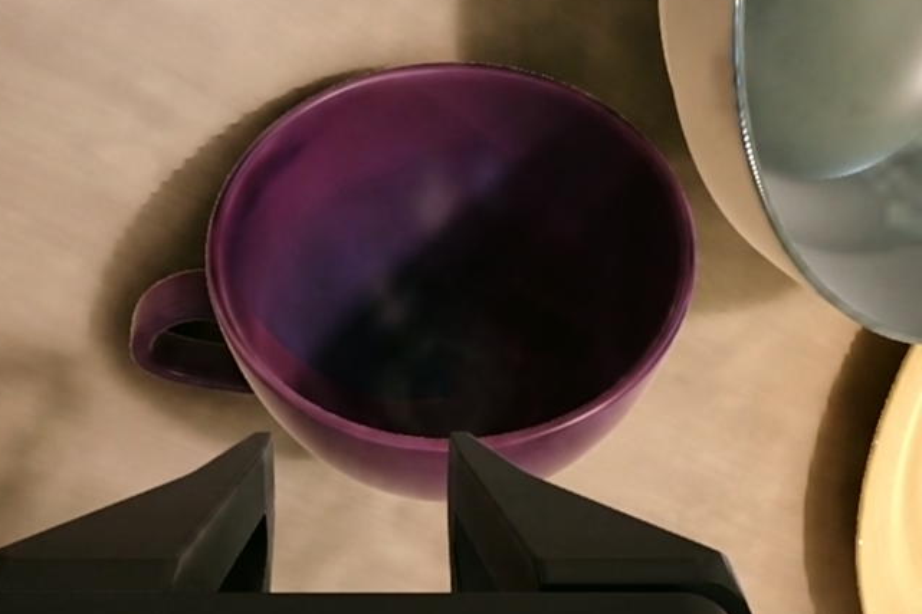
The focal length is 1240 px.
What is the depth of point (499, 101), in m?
0.282
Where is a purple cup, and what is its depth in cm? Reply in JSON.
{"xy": [390, 278], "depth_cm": 31.1}
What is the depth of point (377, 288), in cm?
31.1
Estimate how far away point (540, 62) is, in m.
0.312
